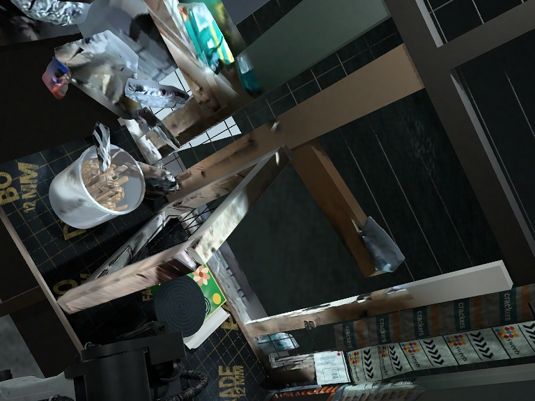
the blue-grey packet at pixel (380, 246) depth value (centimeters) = 92.8
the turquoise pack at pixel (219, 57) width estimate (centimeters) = 5.7
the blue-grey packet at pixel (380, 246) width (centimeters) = 4.6
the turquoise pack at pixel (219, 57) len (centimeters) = 12.6
